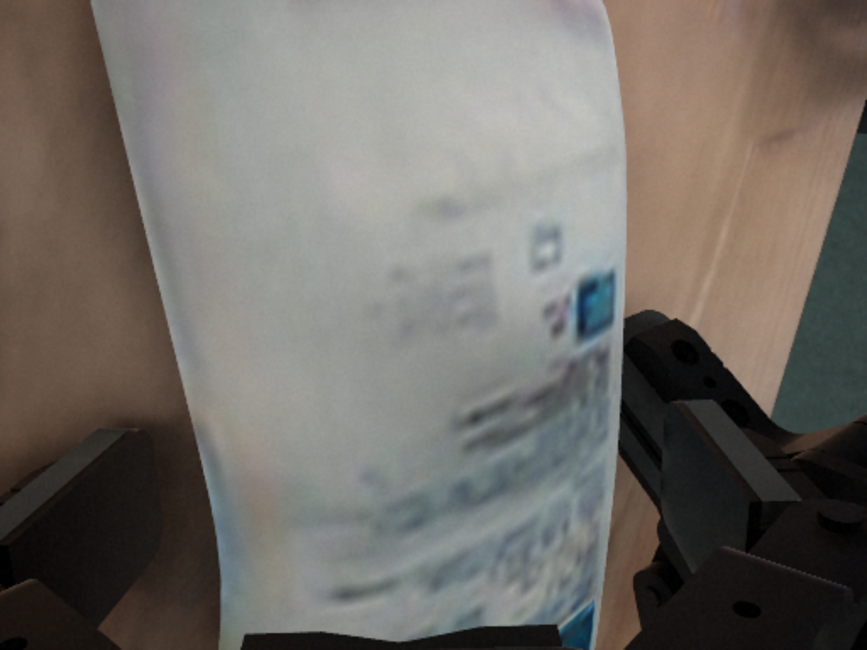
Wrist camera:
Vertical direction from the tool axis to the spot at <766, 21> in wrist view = Up.
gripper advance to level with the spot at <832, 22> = 11 cm.
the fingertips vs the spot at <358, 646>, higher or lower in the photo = Higher.
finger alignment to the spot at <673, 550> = Right by 6 cm, down by 3 cm.
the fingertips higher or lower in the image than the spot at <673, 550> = Higher.
